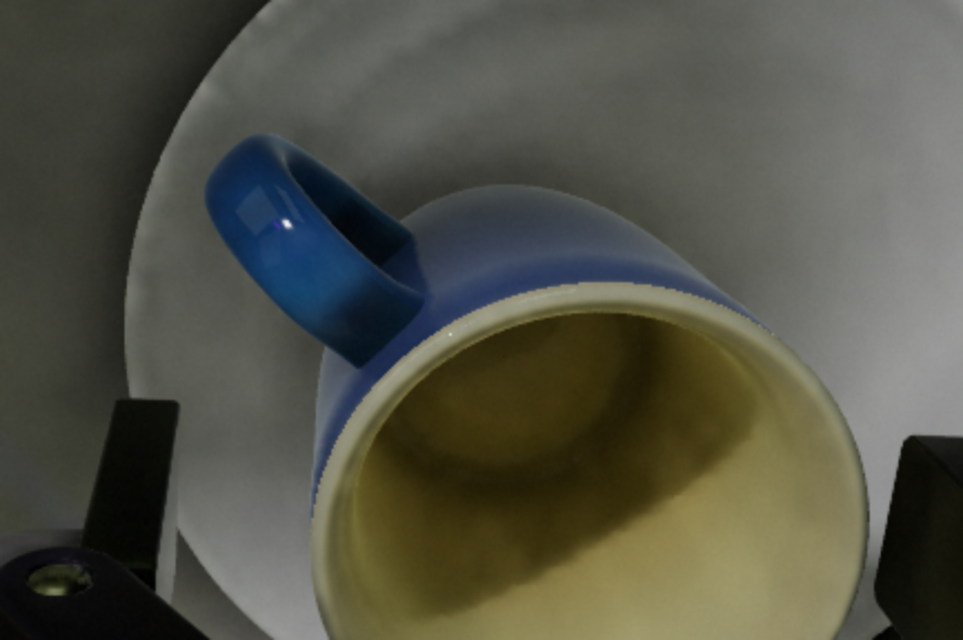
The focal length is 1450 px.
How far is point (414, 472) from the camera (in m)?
0.219
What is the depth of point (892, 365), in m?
0.226
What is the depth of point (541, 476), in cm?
22.2
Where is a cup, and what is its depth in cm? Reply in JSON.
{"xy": [610, 474], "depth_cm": 21.6}
